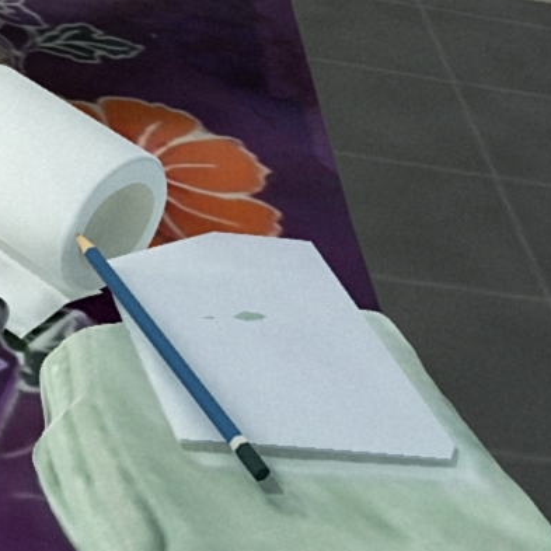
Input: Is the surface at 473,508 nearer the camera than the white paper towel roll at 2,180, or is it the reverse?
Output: the surface at 473,508
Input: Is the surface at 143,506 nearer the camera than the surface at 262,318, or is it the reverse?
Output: the surface at 143,506
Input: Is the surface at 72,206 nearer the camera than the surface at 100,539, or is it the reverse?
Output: the surface at 100,539
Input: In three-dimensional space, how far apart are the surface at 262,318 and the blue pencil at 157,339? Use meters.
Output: approx. 0.061 m
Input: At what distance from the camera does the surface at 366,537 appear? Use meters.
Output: approx. 0.514 m
